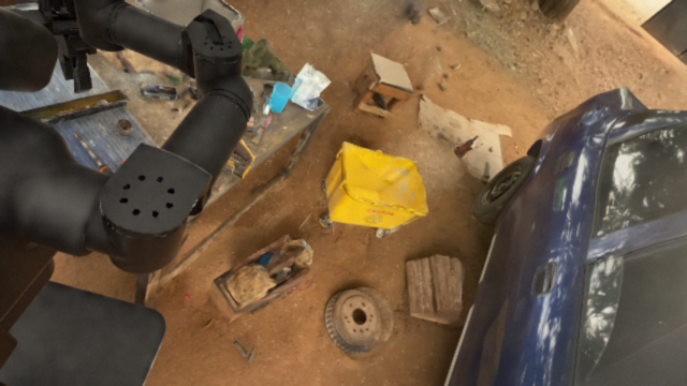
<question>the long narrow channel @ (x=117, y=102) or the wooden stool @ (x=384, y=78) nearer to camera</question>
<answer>long narrow channel</answer>
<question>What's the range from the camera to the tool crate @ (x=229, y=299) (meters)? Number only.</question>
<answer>1.44</answer>
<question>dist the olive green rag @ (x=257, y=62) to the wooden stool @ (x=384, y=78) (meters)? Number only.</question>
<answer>1.32</answer>
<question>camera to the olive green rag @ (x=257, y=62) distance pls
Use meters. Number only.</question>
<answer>1.39</answer>
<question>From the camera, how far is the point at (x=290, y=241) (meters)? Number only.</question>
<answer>1.65</answer>
